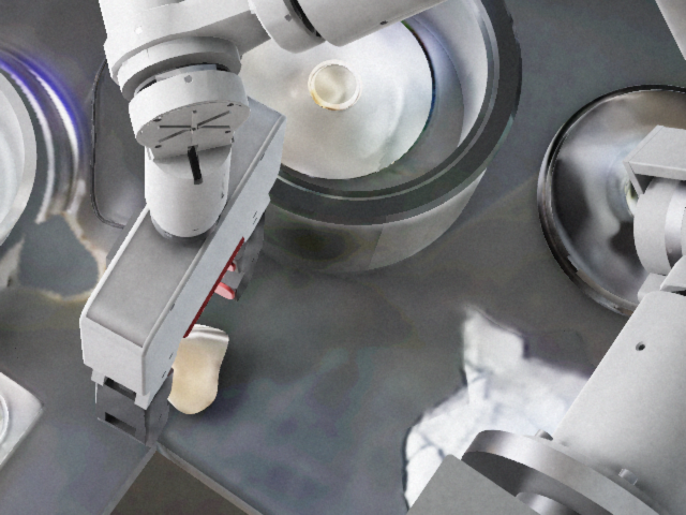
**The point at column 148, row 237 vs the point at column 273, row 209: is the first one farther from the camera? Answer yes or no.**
no

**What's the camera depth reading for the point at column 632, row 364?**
Approximately 1.31 m.

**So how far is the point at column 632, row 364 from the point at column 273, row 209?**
roughly 0.41 m

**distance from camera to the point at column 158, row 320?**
Close to 1.36 m.

